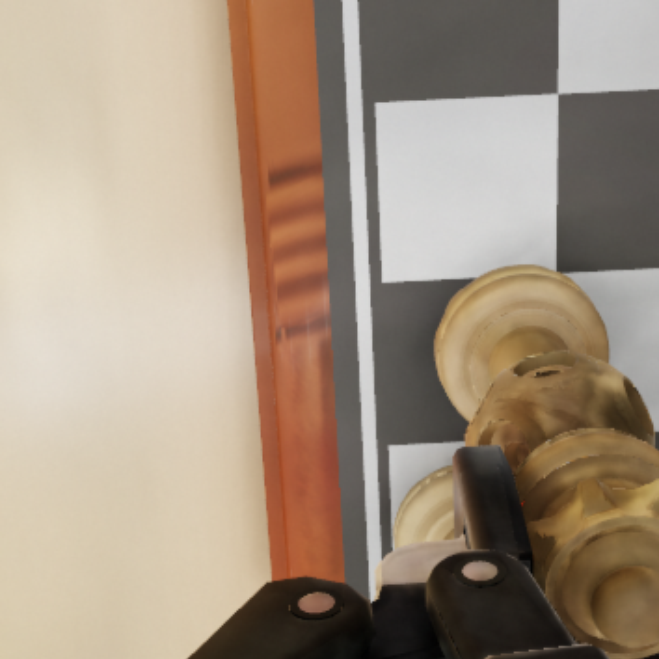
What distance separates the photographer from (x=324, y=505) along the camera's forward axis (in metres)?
0.264

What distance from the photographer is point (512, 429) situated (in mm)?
179

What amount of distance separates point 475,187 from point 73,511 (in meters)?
0.133

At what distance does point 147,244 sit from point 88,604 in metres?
0.099

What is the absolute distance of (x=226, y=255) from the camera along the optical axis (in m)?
0.267

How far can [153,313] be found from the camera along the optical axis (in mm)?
271

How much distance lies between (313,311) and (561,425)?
0.091 metres

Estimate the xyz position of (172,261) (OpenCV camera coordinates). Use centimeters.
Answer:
(-3.8, -1.6, 26.8)

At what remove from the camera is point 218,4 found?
25.2 cm

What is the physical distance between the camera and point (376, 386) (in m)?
0.255

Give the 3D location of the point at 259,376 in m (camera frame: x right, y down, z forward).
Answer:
(-0.017, 0.011, 0.261)

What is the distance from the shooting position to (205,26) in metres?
0.253

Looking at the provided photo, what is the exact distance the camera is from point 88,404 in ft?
0.909

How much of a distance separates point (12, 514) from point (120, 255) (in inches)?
2.95

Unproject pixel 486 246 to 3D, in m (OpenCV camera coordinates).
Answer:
(0.035, -0.018, 0.246)

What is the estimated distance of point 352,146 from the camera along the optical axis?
0.789ft
